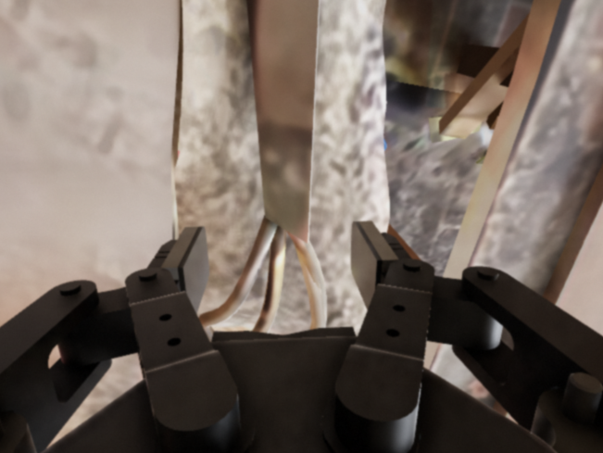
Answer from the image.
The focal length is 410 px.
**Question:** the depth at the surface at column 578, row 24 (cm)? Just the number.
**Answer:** 19.0

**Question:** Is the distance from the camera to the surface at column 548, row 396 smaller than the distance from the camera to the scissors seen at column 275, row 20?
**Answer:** Yes.

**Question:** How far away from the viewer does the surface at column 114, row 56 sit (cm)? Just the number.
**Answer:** 18.2

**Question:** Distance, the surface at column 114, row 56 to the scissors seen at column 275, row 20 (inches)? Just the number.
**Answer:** 3.0

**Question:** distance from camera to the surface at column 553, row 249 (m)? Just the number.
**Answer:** 0.245

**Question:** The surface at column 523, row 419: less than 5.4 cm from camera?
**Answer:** No.

